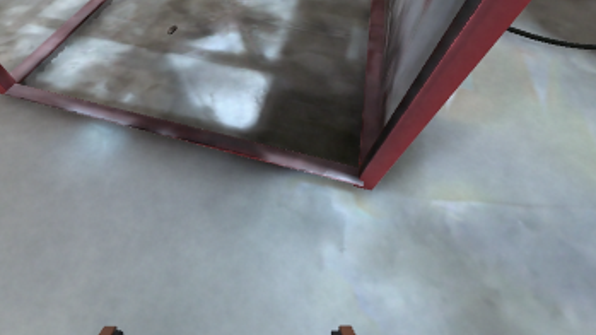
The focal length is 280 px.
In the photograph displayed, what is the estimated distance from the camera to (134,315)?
0.264 metres

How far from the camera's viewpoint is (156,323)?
265 millimetres

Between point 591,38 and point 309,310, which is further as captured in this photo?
point 591,38

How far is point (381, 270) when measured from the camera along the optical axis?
338 millimetres

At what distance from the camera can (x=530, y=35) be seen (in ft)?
2.019

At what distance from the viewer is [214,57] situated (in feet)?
1.558

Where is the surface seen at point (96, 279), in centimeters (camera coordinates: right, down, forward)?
(-22.6, 12.3, 27.1)

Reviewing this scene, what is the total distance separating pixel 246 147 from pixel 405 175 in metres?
0.218

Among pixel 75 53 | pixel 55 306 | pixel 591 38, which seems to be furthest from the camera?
pixel 591 38

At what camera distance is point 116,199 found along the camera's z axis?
0.318 metres

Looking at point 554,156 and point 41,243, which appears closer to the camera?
point 41,243

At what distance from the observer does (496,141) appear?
1.538ft

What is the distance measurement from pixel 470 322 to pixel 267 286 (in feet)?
0.690

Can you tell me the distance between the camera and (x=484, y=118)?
1.606 ft

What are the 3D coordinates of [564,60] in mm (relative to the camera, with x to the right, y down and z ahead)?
(459, -195, 597)

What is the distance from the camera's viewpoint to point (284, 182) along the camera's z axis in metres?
0.373

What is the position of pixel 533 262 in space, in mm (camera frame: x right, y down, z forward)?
(255, 107, 378)

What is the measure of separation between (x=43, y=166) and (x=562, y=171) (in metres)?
0.711

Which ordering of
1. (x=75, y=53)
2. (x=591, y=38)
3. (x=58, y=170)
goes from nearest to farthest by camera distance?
(x=58, y=170) → (x=75, y=53) → (x=591, y=38)

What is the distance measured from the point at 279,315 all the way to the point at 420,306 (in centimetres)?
15.0

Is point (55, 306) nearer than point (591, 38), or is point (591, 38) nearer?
point (55, 306)

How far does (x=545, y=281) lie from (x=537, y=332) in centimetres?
6.0

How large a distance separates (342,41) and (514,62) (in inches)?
12.01
